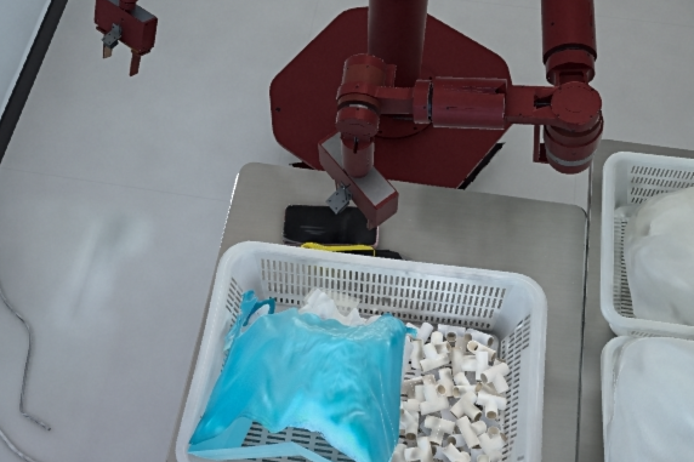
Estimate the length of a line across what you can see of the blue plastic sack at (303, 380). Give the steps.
Real size ≈ 20.2 cm
Edge pixels: (291, 455), (315, 314)
Size in the image = √((315 - 291)² + (455 - 314)²) = 143 px
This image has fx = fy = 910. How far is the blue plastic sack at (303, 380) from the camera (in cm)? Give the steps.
Distance from the camera = focal length × real size / size in the image = 910 × 20.2 / 143 = 128.5 cm
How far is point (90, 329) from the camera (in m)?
2.309
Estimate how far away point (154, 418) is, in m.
2.190
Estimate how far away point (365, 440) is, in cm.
118.2
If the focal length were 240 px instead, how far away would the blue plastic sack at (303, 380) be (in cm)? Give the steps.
Distance from the camera = focal length × real size / size in the image = 240 × 20.2 / 143 = 33.9 cm
